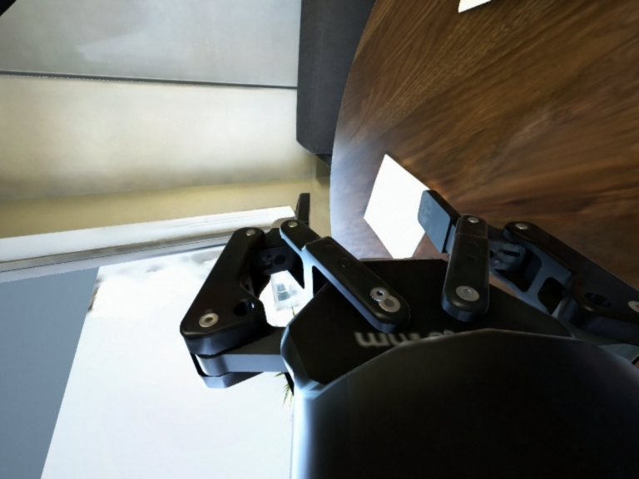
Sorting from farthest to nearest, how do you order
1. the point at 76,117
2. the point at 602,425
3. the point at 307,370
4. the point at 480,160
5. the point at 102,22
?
the point at 76,117 > the point at 102,22 > the point at 480,160 > the point at 307,370 > the point at 602,425

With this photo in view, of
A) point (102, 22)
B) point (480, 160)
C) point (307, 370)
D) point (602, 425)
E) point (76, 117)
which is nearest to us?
point (602, 425)

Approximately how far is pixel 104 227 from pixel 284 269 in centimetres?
146.0

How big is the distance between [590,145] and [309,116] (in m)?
1.309

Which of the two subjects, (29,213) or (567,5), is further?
(29,213)

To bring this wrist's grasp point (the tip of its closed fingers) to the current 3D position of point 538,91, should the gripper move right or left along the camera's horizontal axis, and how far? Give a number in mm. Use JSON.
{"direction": "right", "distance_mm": 144}

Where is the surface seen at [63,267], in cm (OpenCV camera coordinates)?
(-120.8, 13.2, 123.4)

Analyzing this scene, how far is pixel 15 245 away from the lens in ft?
3.636

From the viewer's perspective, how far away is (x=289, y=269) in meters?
0.126

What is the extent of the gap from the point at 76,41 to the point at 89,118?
11.87 inches

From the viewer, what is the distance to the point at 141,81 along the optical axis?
1.195 m

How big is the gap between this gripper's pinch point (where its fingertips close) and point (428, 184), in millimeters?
190

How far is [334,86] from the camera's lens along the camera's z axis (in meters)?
1.272

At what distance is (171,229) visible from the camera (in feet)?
4.415

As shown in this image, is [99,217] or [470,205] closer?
[470,205]

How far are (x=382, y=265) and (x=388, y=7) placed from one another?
0.394m

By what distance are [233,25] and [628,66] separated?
1.492 metres

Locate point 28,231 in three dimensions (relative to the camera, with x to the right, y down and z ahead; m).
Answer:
(-1.250, -0.034, 1.123)

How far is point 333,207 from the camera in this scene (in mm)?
578

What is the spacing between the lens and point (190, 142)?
4.729 feet

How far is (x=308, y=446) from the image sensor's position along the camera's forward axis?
0.149 ft

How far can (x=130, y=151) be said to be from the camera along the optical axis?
4.444ft

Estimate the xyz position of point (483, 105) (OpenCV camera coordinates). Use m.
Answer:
(0.154, -0.126, 0.245)

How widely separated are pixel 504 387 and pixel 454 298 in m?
0.042

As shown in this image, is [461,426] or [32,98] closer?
[461,426]

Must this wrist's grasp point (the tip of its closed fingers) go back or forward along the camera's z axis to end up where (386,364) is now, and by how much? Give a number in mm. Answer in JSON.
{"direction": "back", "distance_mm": 127}

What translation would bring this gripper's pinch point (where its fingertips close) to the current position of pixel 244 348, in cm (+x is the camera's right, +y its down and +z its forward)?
(-5.0, 5.7, -9.4)
